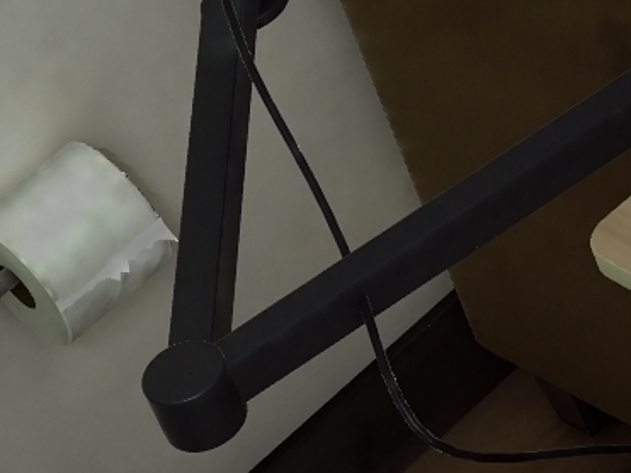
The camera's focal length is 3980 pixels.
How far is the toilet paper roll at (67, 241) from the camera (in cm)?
305.0
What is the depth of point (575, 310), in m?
3.211
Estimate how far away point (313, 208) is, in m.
3.307
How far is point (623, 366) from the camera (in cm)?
321.0
